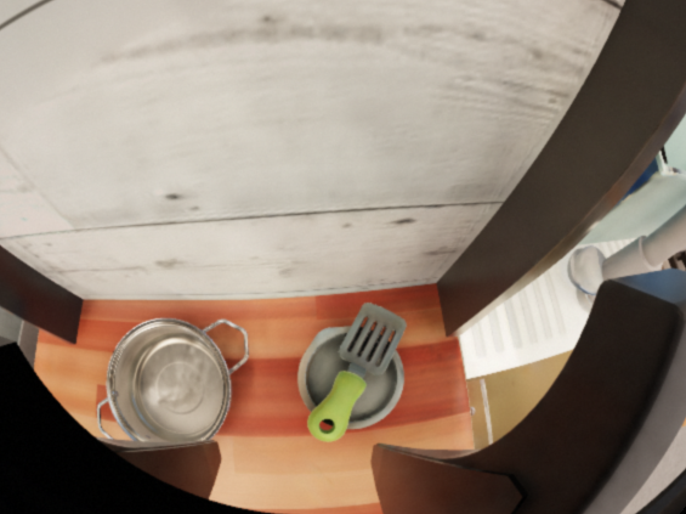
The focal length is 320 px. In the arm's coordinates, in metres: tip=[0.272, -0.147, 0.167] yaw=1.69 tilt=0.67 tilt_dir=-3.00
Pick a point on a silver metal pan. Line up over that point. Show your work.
Silver metal pan: at (175, 365)
Going straight down, the gripper lands at: (305, 428)
Offset right in the picture ≈ -0.101 m
Offset up in the picture ≈ 0.041 m
Picture right, in the arm's axes = (cos(yaw), sin(yaw)) = (cos(1.69), sin(1.69)) = (-0.119, 0.993)
Picture up, in the arm's axes = (-sin(yaw), cos(yaw)) = (-0.993, -0.119)
Move = offset right × picture right + offset up × picture up = -0.101 × (-0.119, 0.993) + 0.041 × (-0.993, -0.119) = (-0.029, -0.105) m
New position = tip + move = (0.272, -0.147) + (-0.029, -0.105) = (0.243, -0.252) m
Distance to move = √((-0.029)² + (-0.105)²) = 0.109 m
Lined up to begin with (within 0.02 m)? 0.109 ≥ 0.02, so no
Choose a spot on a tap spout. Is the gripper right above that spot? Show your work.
Tap spout: at (673, 243)
Going straight down, the gripper lands at: (305, 428)
Offset right in the picture ≈ 0.278 m
Offset up in the picture ≈ 0.077 m
Picture right, in the arm's axes = (cos(yaw), sin(yaw)) = (cos(1.69), sin(1.69)) = (-0.119, 0.993)
Picture up, in the arm's axes = (-sin(yaw), cos(yaw)) = (-0.993, -0.119)
Move = offset right × picture right + offset up × picture up = 0.278 × (-0.119, 0.993) + 0.077 × (-0.993, -0.119) = (-0.110, 0.267) m
New position = tip + move = (0.272, -0.147) + (-0.110, 0.267) = (0.162, 0.120) m
Distance to move = √((-0.110)² + 0.267²) = 0.289 m
Lined up (within 0.02 m)? 0.289 ≥ 0.02, so no
